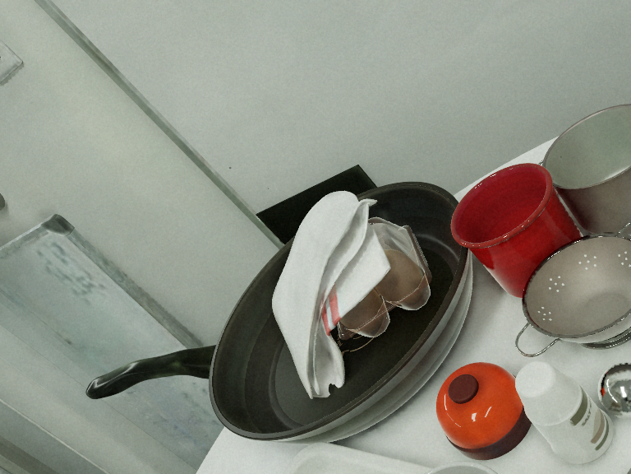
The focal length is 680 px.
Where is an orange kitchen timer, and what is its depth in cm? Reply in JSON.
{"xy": [472, 408], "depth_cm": 48.1}
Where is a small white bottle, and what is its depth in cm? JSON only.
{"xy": [582, 423], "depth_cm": 42.5}
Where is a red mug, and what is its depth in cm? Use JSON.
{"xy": [523, 202], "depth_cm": 59.8}
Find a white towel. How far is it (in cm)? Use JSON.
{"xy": [319, 276], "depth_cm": 62.3}
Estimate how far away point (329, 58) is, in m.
0.853
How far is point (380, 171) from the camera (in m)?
0.957
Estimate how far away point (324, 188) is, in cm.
99.9
